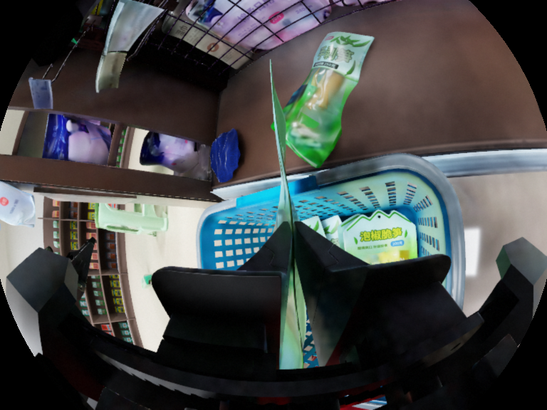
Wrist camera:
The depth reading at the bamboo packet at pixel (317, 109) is 250 mm.
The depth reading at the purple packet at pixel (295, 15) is 248 mm.
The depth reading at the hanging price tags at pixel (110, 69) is 136 mm.
